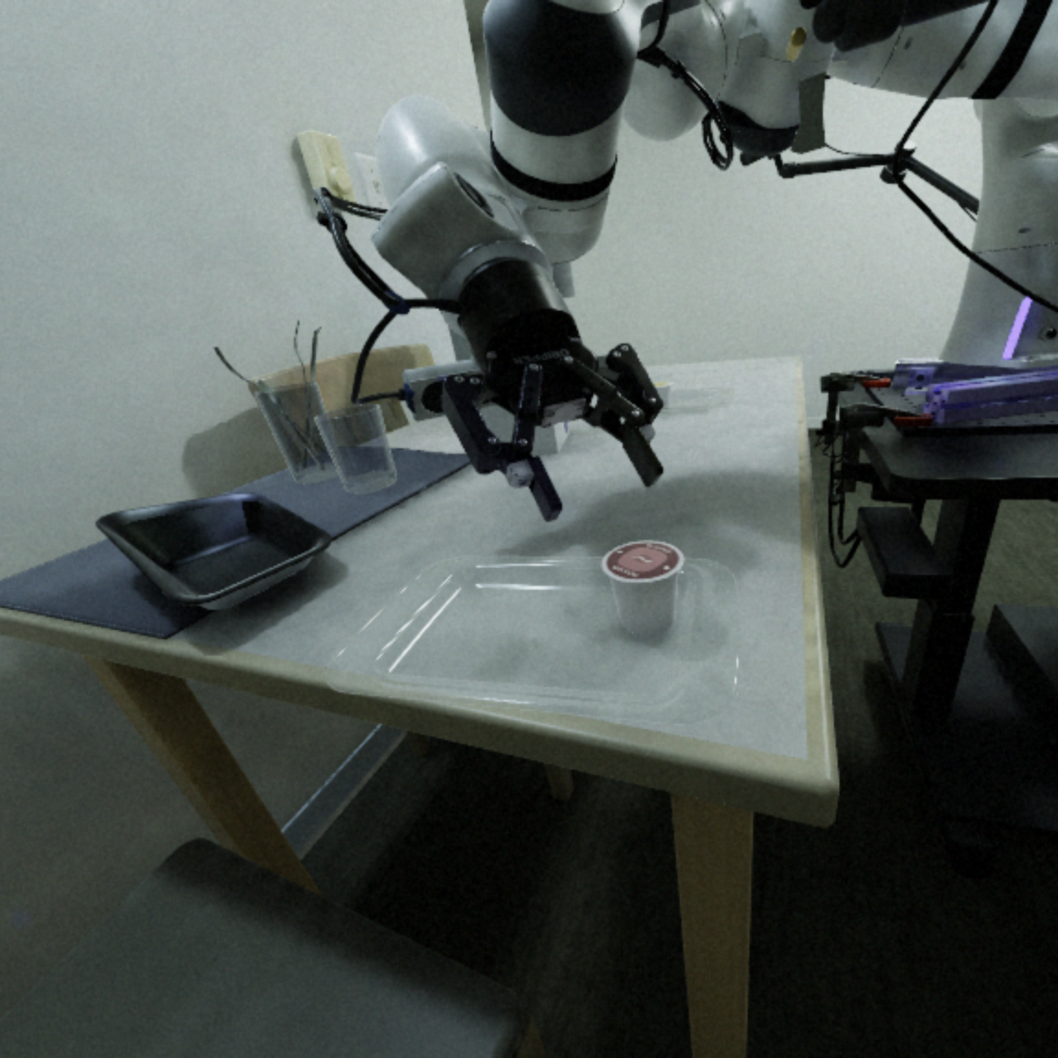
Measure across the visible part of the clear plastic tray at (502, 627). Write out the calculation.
Real size ≈ 24.1 cm
Opposite edges: (351, 635), (741, 642)
Size in pixels = √((741 − 351)² + (642 − 635)²) = 390 px
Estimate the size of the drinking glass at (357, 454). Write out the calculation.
Real size ≈ 11.8 cm
Opposite edges: (346, 407), (367, 492)
Size in pixels = √((367 − 346)² + (492 − 407)²) = 88 px
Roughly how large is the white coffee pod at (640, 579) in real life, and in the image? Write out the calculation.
Real size ≈ 6.0 cm
Opposite edges: (632, 633), (646, 540)
Size in pixels = √((646 − 632)² + (633 − 540)²) = 94 px
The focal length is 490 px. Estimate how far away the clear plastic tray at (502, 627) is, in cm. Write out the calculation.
Depth = focal length × real size / size in pixels = 490 × 24.1 / 390 = 30.3 cm
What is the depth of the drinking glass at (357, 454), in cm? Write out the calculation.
Depth = focal length × real size / size in pixels = 490 × 11.8 / 88 = 65.7 cm
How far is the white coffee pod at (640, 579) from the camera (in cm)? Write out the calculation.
Depth = focal length × real size / size in pixels = 490 × 6.0 / 94 = 31.3 cm
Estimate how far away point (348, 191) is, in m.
0.972
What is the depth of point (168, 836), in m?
0.785
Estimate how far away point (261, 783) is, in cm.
92.3
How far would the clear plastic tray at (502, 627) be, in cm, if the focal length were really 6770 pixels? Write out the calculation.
Depth = focal length × real size / size in pixels = 6770 × 24.1 / 390 = 418.4 cm
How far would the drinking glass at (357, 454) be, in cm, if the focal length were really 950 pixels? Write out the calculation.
Depth = focal length × real size / size in pixels = 950 × 11.8 / 88 = 127.4 cm
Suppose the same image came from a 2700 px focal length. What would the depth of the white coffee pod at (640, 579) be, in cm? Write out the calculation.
Depth = focal length × real size / size in pixels = 2700 × 6.0 / 94 = 172.3 cm
